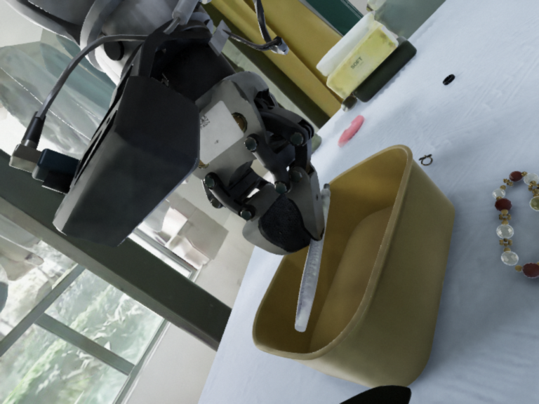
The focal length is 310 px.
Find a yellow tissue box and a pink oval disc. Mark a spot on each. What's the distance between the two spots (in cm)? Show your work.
Yellow tissue box: at (347, 73), depth ≈ 54.7 cm
Pink oval disc: at (361, 120), depth ≈ 51.2 cm
Gap across the image ≈ 9.2 cm
Depth gap = 54.7 - 51.2 = 3.5 cm
Straight-line distance = √(gap across the image² + depth gap²) = √(9.2² + 3.5²) = 9.8 cm
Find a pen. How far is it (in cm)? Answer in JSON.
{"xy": [310, 282], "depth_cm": 19.0}
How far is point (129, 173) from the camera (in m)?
0.098
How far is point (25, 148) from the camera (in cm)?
11.7
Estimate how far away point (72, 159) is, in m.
0.126
